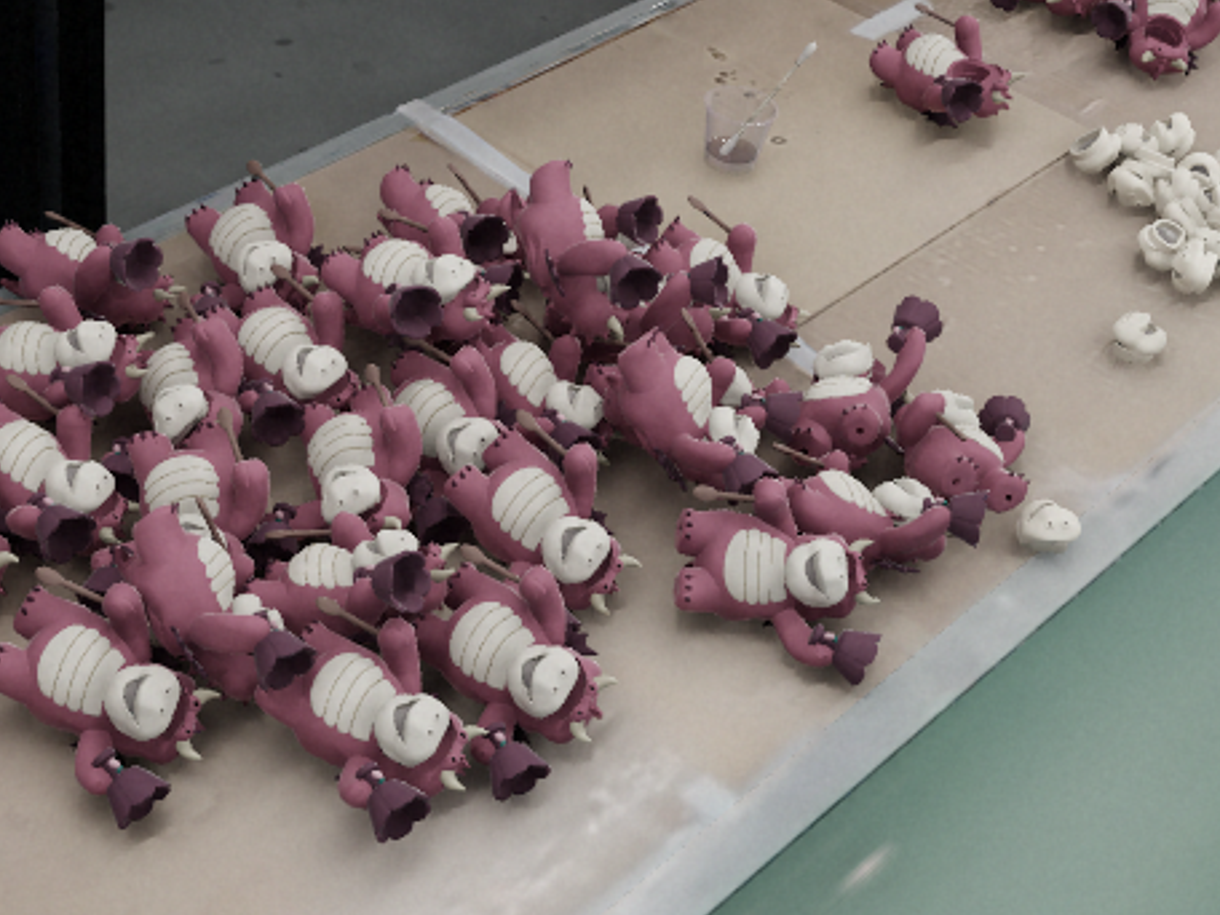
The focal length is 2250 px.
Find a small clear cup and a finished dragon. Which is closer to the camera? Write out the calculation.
Small clear cup: pixel (726, 153), depth ≈ 112.0 cm
Finished dragon: pixel (485, 659), depth ≈ 81.5 cm
Comparison: 81.5 < 112.0
Closer: finished dragon
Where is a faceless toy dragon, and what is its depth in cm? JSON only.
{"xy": [1154, 25], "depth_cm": 127.4}
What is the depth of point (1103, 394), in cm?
103.8
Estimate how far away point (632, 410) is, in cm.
90.3
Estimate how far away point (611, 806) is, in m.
0.810
